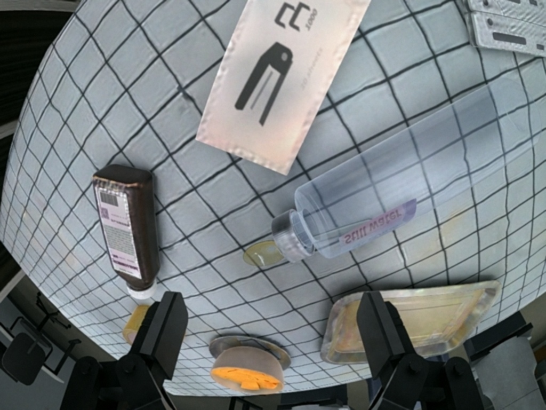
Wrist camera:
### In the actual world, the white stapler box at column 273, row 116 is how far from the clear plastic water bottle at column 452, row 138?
11.4 centimeters.

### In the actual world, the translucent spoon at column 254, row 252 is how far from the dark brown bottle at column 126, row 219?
13.2 centimeters.

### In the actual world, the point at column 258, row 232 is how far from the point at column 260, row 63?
16.1 centimeters.

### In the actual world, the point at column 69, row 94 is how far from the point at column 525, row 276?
65.5 centimeters.

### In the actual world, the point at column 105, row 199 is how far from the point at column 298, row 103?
19.4 centimeters.

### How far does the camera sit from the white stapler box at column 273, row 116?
13.5 centimeters.

